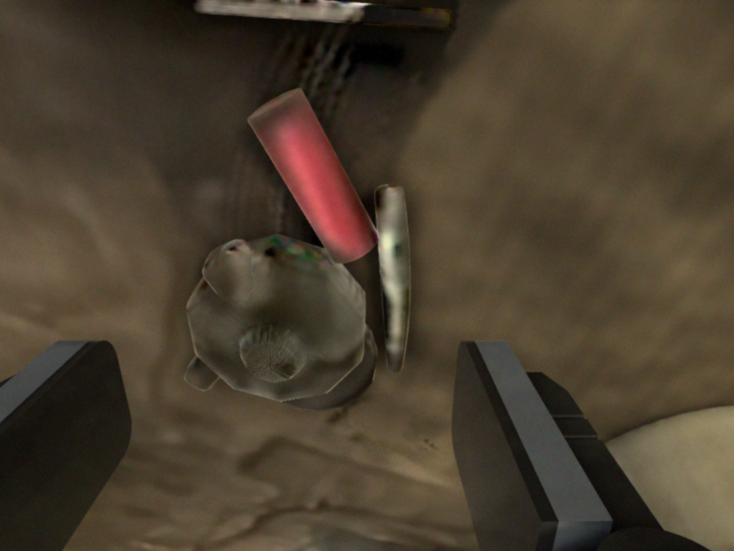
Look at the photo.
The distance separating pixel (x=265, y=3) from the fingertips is 0.06 m.
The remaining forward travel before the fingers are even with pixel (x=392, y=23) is 0.01 m.
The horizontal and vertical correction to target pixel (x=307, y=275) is 0.00 m to the right and 0.02 m up.
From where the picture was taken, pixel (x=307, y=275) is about 0.08 m away.
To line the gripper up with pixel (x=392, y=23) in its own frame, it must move 0.06 m up.
